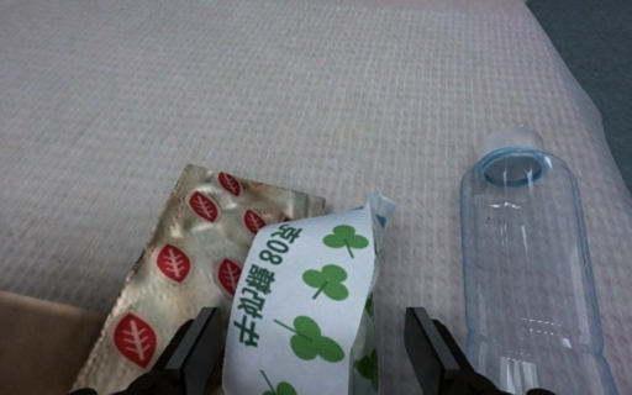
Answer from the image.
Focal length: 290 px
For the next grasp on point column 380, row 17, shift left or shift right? Right.
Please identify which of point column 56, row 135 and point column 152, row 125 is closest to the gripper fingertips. Point column 152, row 125.
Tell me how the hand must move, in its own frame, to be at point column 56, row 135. Left 21.9 cm; up 8.2 cm; forward 12.8 cm.
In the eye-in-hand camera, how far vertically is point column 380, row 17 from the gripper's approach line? Up 21.6 cm.
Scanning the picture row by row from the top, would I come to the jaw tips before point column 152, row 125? No.
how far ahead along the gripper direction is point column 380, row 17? 26.7 cm.
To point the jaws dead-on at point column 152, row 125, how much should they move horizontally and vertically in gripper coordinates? Left 14.2 cm; up 9.0 cm.
